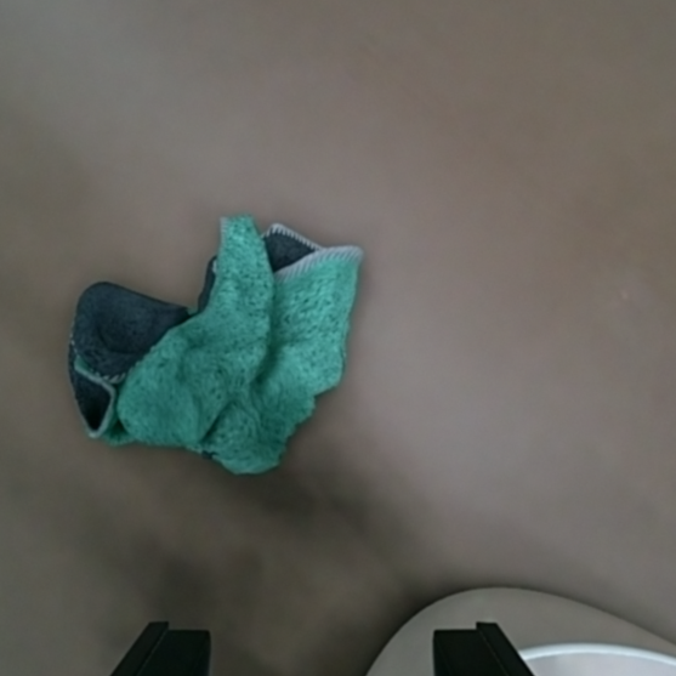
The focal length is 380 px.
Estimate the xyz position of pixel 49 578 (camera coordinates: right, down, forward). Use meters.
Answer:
(-0.145, 0.120, 0.185)

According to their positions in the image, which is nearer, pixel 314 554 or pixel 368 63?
pixel 314 554

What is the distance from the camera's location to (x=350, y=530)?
19.4 cm

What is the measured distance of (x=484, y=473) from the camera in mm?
200

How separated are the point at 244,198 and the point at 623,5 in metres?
0.255

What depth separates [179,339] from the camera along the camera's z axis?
6.34 inches

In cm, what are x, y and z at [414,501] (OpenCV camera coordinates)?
(3.9, 8.4, 19.7)

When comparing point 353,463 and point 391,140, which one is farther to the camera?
point 391,140

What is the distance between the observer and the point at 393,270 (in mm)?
210

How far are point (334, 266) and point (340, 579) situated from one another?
156mm

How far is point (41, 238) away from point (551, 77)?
12.04 inches

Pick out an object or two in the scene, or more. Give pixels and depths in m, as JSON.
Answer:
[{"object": "green cloth", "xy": [283, 302], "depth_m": 0.186}]

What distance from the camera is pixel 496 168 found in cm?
21.9

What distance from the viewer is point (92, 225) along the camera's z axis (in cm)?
20.6

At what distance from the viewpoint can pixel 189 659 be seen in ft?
0.250

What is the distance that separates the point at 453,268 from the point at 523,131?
0.302 ft

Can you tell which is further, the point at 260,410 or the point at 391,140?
the point at 391,140

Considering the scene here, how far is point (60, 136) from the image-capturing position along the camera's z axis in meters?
0.211
